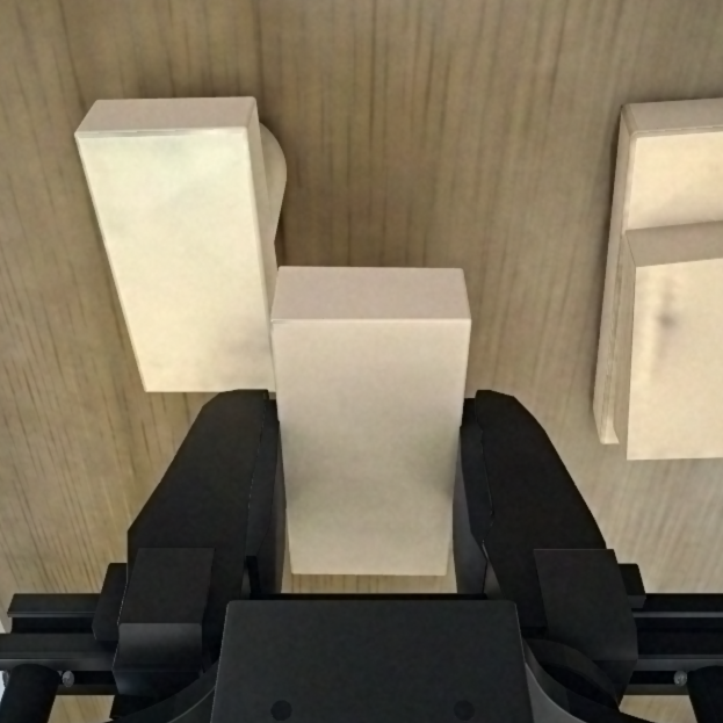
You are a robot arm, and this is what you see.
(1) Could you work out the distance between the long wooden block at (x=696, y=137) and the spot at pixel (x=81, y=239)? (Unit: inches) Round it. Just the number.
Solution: 6
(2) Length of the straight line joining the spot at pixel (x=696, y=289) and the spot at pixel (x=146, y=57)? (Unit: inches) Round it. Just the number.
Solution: 5
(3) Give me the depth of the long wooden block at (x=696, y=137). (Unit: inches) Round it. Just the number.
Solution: 7
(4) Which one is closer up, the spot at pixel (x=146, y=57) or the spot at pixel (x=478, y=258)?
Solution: spot at pixel (x=146, y=57)
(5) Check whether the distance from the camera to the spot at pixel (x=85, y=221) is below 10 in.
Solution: Yes
